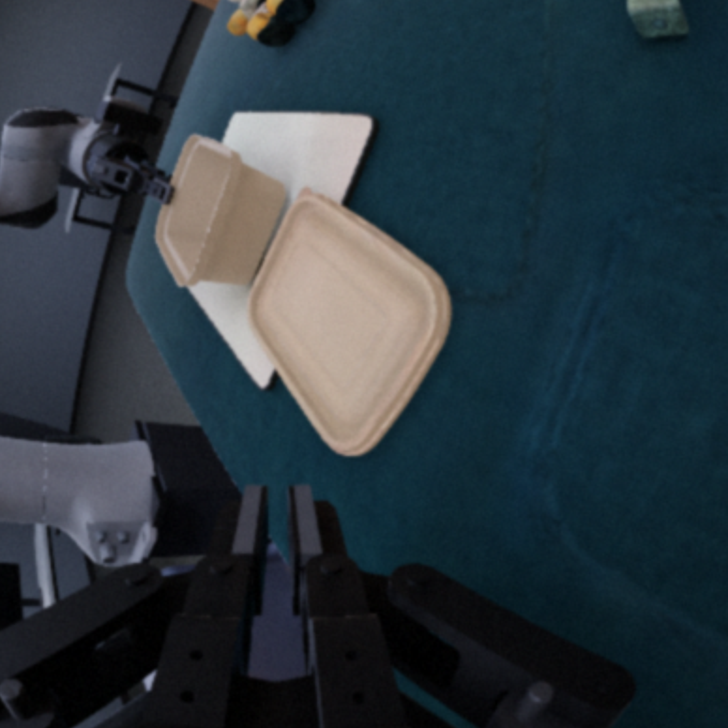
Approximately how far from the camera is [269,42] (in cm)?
39.3

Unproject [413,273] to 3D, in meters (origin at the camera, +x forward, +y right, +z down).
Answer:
(0.237, 0.027, -0.048)

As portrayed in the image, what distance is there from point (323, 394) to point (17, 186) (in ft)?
1.737

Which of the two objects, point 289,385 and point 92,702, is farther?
point 289,385

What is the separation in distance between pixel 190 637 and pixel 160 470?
1.687ft

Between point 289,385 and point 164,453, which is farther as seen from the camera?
point 164,453

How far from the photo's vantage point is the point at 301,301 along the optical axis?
30.4cm

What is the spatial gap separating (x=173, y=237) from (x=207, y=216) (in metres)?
0.047

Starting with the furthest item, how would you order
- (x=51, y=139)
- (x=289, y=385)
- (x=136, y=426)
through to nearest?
(x=136, y=426), (x=51, y=139), (x=289, y=385)

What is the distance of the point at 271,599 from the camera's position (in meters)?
0.454

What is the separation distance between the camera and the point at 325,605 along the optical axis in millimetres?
83

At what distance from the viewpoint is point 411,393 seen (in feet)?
0.784

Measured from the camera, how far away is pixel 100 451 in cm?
50.3

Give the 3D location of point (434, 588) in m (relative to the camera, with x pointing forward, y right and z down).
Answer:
(0.089, 0.017, 0.048)

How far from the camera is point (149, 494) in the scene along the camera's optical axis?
0.503 m

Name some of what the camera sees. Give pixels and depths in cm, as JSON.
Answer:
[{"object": "beige food container", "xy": [235, 237], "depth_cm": 33.5}]

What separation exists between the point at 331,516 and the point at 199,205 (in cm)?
42.7

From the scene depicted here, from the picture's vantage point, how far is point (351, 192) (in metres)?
0.293
